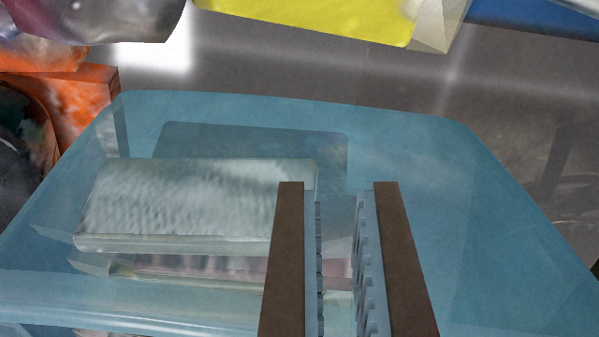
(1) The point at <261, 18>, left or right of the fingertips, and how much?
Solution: 1.9 cm to the left
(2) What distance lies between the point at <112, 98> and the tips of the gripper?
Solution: about 12.4 cm
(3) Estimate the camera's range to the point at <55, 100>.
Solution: about 21.0 cm
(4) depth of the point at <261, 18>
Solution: about 18.0 cm
